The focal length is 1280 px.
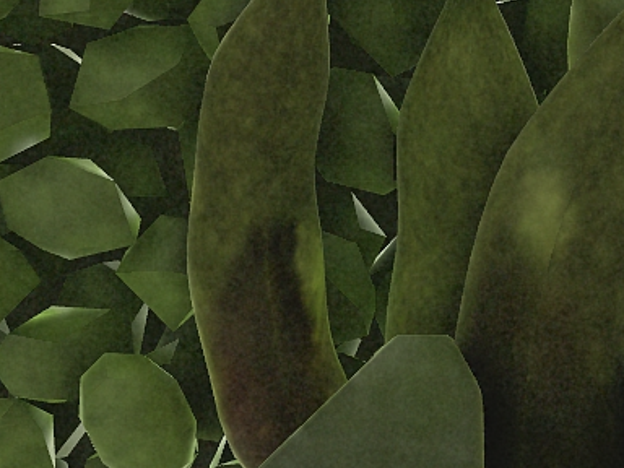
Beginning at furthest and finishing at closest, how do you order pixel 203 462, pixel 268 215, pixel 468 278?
pixel 203 462
pixel 268 215
pixel 468 278

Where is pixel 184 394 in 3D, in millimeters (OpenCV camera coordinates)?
(-12, 15, 119)

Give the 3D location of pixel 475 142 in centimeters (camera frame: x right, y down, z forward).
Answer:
(1.3, -0.7, 9.9)

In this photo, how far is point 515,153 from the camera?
7.9 centimetres

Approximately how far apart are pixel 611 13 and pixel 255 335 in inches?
1.51

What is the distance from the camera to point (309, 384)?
108mm

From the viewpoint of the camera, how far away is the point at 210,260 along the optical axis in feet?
0.343

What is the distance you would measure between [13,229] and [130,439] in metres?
0.022

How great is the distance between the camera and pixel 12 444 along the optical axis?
0.392ft

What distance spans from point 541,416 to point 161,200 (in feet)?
0.162

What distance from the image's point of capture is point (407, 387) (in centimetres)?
7.2

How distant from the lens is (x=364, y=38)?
108mm

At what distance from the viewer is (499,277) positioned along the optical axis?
0.261ft

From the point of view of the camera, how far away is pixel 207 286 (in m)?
0.105

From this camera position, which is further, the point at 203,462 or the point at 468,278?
the point at 203,462
